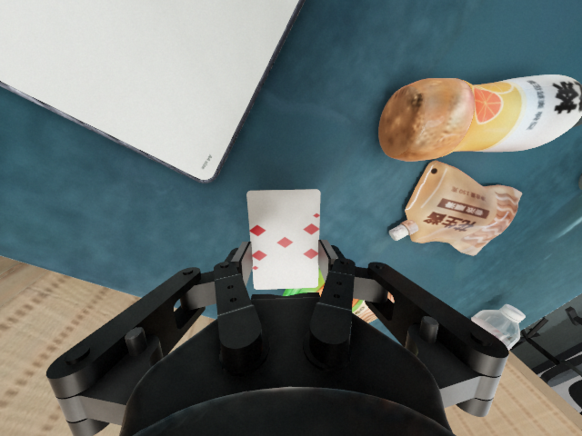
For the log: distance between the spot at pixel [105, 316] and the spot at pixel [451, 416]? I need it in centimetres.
118.9
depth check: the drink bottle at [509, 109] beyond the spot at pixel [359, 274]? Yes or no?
yes
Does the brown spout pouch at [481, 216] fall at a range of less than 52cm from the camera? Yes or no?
yes
